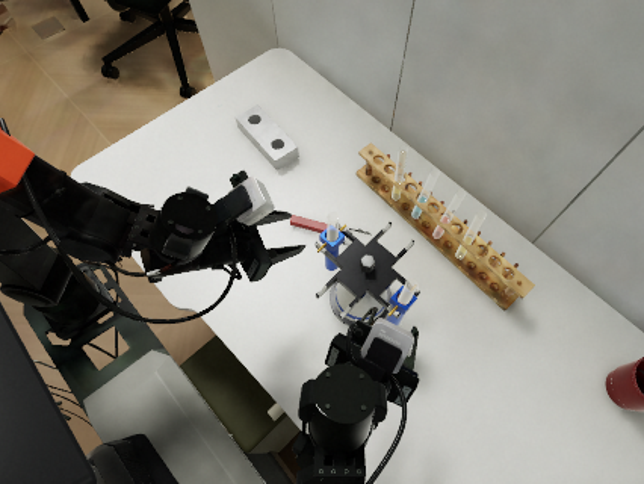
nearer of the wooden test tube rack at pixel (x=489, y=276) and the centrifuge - the centrifuge
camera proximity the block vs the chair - the block
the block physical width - 0.066 meters
